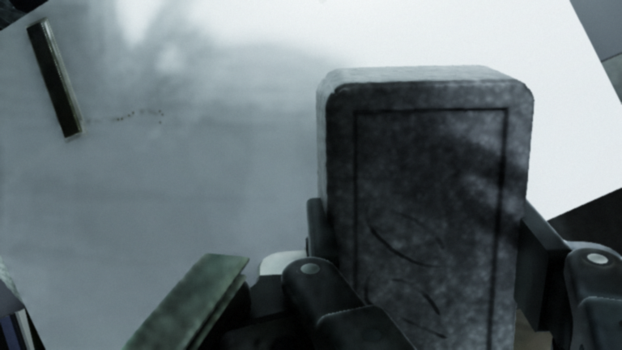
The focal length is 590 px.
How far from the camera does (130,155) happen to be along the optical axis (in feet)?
0.96

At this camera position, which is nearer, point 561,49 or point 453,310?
point 453,310

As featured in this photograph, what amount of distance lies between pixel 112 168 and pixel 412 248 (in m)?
0.19

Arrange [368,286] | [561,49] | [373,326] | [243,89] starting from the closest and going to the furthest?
[373,326] < [368,286] < [561,49] < [243,89]

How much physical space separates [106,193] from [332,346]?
0.23 metres

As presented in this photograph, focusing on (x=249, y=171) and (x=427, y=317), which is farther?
(x=249, y=171)

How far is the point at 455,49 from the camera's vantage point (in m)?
0.26

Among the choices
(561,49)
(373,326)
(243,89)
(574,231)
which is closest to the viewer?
(373,326)

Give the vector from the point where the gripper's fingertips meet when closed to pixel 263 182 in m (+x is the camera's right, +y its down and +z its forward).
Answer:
(-0.051, -0.009, 0.108)

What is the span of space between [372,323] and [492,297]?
0.225 feet

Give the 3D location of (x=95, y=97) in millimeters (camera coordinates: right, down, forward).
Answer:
(-107, -38, 293)

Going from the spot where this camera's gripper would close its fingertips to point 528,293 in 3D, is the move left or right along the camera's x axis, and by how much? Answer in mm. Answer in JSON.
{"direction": "right", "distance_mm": 24}

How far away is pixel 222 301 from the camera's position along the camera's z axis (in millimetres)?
109

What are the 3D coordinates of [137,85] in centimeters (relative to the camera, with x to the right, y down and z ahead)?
(-8.5, -4.4, 28.8)

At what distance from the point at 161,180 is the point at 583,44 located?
20.1 cm

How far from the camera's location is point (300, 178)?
10.85 inches

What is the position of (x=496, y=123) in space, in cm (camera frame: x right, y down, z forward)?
(4.5, -1.3, 14.3)

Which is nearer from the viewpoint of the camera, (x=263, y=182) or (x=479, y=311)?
(x=479, y=311)

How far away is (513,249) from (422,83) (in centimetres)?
4.9

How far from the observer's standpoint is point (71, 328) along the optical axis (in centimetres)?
30.5

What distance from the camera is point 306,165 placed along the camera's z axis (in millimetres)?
275

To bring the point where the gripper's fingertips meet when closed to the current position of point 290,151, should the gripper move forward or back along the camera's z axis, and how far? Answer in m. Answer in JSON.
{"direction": "forward", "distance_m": 0.104}

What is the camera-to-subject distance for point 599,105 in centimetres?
24.8

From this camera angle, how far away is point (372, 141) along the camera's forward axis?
143mm

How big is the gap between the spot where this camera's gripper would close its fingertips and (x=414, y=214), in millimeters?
23

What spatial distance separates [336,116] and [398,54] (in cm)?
13.3

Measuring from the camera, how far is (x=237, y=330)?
0.12 meters
